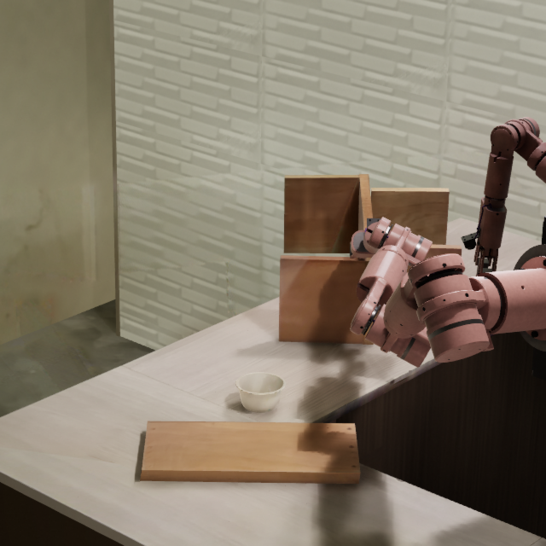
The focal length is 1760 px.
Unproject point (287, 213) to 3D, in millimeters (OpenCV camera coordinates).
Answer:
(33, -130, 3869)

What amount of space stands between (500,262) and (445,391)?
1.652 feet

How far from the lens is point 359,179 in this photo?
3.837m

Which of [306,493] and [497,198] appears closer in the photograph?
[306,493]

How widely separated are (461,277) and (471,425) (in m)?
1.054

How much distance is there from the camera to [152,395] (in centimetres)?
323.2

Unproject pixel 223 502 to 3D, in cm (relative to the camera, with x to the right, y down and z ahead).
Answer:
(-8.0, 37.5, 286.9)

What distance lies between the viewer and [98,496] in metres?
2.884

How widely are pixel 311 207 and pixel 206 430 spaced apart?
928mm

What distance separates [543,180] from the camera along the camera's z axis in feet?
11.419

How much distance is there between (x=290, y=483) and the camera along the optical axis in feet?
9.623

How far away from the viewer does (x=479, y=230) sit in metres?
3.557

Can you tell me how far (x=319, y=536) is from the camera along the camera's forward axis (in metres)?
2.776

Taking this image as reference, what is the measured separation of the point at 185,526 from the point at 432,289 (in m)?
0.580

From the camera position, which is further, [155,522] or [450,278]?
[155,522]

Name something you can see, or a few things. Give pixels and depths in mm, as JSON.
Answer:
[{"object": "loose brown board", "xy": [303, 444], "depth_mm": 3015}, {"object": "off-white container", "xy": [251, 392], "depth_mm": 3224}]

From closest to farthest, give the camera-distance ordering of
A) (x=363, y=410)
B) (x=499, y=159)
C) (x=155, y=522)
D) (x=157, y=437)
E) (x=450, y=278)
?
(x=450, y=278) → (x=155, y=522) → (x=157, y=437) → (x=363, y=410) → (x=499, y=159)

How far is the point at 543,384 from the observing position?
376.6 centimetres
